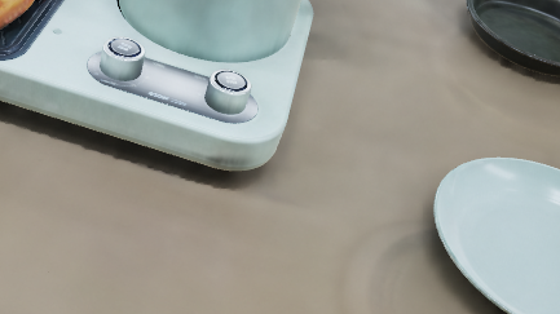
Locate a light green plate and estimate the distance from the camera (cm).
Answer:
[514,240], 73.6 cm

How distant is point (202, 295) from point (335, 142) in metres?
0.22

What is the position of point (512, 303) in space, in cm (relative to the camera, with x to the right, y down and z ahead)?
(16.9, 10.7, 67.9)

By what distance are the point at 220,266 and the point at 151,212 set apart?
67mm

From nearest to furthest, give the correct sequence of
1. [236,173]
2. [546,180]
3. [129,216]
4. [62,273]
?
[62,273]
[129,216]
[236,173]
[546,180]

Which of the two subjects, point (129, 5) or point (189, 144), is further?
point (129, 5)

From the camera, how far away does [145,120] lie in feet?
2.17

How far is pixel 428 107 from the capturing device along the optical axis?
860 millimetres

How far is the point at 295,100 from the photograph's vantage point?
31.97 inches

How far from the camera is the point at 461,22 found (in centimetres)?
100.7

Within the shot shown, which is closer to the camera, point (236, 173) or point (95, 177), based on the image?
point (95, 177)

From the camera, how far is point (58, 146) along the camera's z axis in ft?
2.24

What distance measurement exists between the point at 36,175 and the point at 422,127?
0.36 meters

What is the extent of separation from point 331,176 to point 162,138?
0.501ft

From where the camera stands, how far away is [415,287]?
672 mm

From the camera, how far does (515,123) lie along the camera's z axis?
87.8cm

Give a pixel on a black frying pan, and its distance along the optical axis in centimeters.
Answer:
(502, 21), 102.6 centimeters

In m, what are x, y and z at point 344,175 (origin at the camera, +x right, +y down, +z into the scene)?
(0.053, 0.015, 0.749)

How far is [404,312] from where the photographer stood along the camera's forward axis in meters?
0.65

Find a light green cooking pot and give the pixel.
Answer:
(192, 22)
